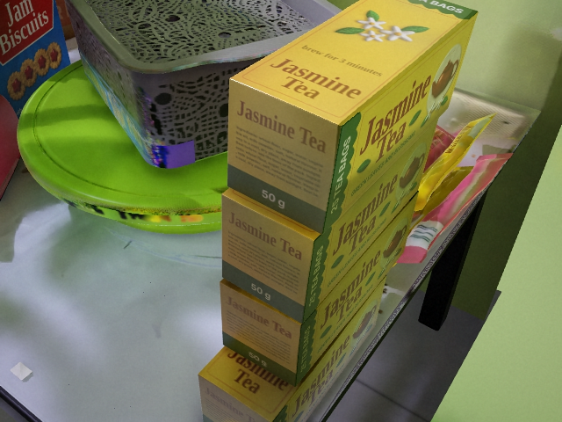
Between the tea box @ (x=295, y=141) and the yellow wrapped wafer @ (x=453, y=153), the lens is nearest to the tea box.
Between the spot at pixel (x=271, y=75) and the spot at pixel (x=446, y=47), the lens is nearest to the spot at pixel (x=271, y=75).
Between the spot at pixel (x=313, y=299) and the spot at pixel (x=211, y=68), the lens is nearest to the spot at pixel (x=313, y=299).
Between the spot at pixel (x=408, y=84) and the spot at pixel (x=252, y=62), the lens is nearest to the spot at pixel (x=408, y=84).
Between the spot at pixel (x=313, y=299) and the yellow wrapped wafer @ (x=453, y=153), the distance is twelve inches.
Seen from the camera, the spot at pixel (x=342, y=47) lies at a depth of eleven inches.
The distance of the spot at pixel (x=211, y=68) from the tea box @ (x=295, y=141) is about eight inches.
